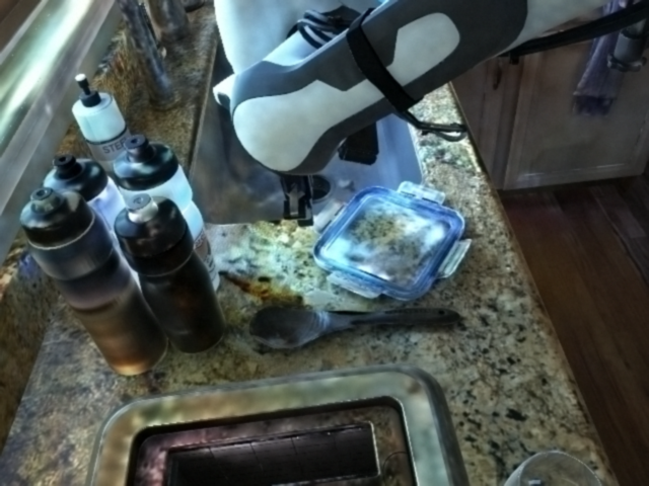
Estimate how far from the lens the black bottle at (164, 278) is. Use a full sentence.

The estimated depth of the black bottle at (164, 278) from the camera is 22.3 inches.

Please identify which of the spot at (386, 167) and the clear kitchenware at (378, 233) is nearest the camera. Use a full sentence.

Of the clear kitchenware at (378, 233) and the spot at (386, 167), the one nearer the lens is the clear kitchenware at (378, 233).

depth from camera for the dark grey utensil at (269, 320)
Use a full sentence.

Relative to the camera, the dark grey utensil at (269, 320) sits at a depth of 27.0 inches.

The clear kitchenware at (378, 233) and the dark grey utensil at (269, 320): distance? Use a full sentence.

The actual distance between the clear kitchenware at (378, 233) and the dark grey utensil at (269, 320) is close to 8.0 inches.

